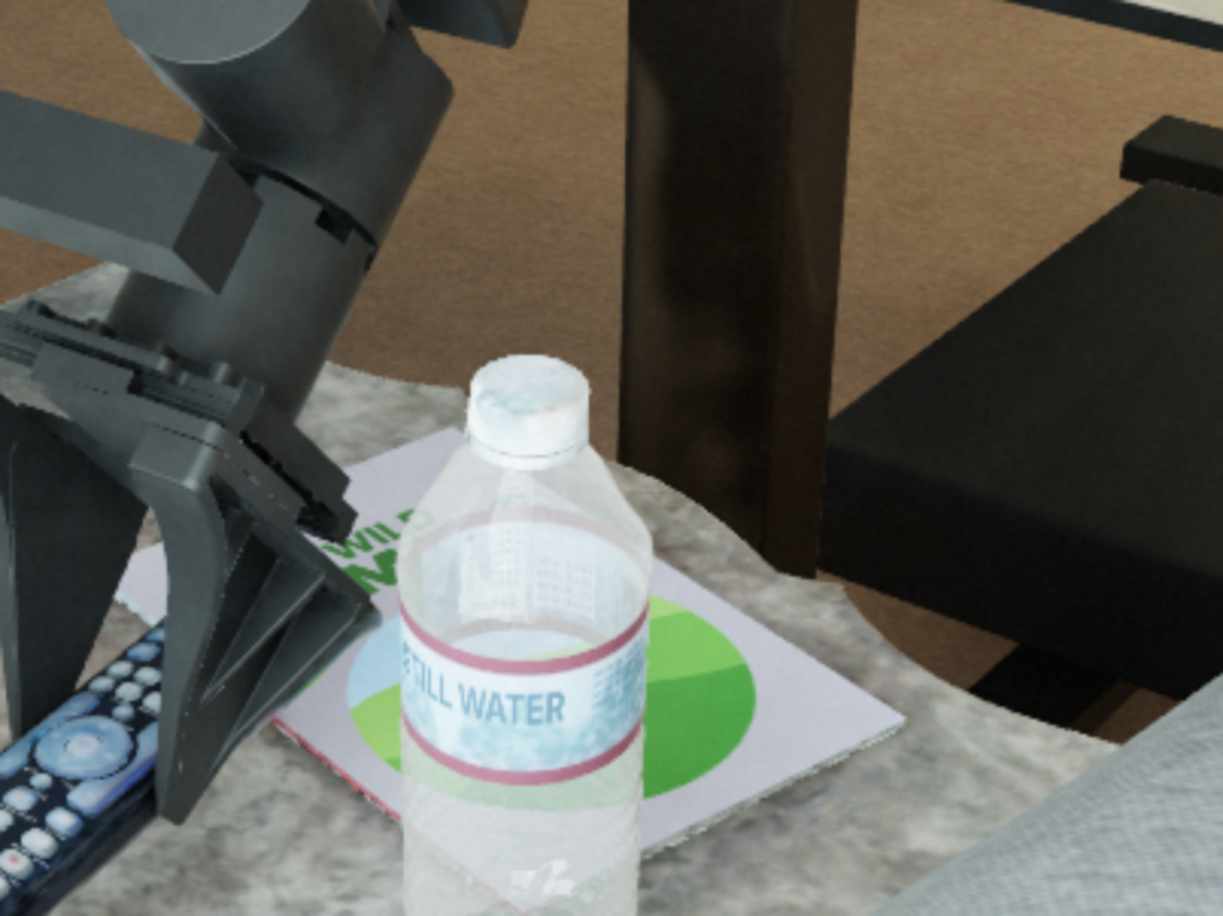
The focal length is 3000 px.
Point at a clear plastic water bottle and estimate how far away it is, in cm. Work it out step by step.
Position in the image: (511, 790)
Endpoints: (401, 730), (643, 736)
Apparent size = sqrt((643 - 401)^2 + (736 - 730)^2) = 242 px
True size ≈ 6.2 cm
Distance from the camera = focal length * true size / apparent size = 3000 * 6.2 / 242 = 76.9 cm
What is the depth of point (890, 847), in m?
0.877
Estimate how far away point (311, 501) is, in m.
0.800
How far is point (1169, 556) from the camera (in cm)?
165.2
